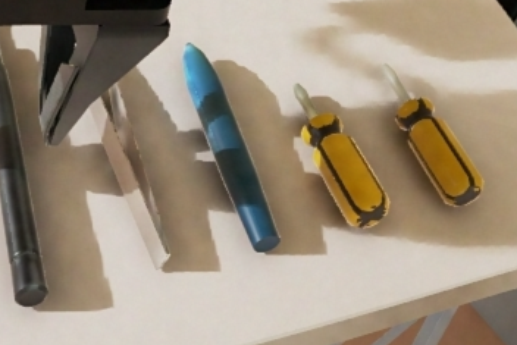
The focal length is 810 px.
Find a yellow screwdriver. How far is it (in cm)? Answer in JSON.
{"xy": [341, 181], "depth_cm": 29.8}
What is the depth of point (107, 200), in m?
0.283
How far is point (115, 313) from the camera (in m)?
0.252
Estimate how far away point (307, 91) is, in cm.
34.9
